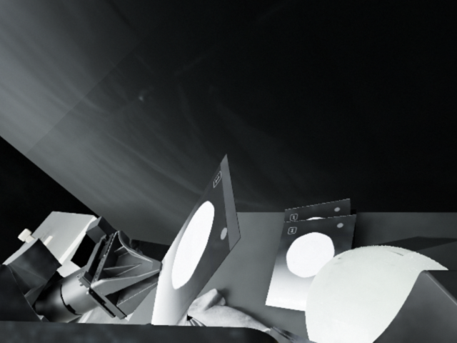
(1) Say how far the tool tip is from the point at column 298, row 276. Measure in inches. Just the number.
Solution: 17.1
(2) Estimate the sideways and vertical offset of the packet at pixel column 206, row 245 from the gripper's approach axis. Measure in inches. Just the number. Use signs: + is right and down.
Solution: [-0.1, 1.0]
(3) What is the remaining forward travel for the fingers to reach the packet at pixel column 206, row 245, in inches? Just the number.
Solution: 4.0
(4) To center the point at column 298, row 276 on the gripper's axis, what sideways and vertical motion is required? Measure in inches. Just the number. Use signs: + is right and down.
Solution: [6.0, 9.6]
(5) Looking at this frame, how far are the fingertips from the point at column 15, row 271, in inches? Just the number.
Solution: 13.8
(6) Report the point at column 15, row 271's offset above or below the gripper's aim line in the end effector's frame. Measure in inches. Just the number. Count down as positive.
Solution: 5.8
